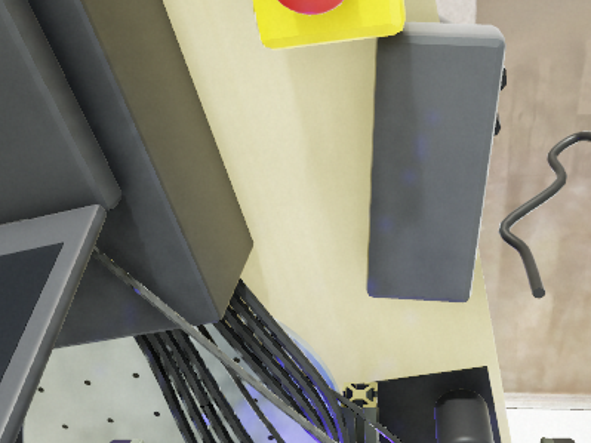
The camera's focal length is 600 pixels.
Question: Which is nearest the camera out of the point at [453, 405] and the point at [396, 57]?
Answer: the point at [396, 57]

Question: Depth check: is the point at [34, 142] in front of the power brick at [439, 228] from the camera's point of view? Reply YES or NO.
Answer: YES

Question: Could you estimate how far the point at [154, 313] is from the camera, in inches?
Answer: about 13.0in

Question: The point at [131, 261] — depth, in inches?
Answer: about 12.5in

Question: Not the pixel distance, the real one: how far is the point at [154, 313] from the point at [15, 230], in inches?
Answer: about 3.2in

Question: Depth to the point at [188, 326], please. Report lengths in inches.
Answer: about 12.2in

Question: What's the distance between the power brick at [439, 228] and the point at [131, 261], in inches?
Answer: about 6.6in

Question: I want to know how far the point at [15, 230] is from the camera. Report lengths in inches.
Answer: about 11.1in

